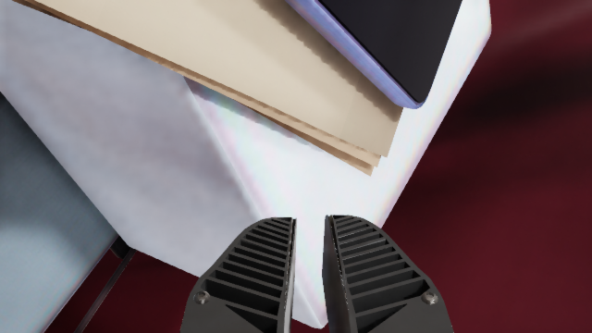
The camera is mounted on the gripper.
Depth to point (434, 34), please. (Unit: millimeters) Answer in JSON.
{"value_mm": 258}
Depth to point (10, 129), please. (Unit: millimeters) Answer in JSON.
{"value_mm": 284}
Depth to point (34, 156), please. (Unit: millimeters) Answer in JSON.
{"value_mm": 300}
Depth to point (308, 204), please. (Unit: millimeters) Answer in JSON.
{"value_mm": 252}
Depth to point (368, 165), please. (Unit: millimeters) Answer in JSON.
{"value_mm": 286}
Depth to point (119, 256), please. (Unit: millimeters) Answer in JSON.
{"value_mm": 379}
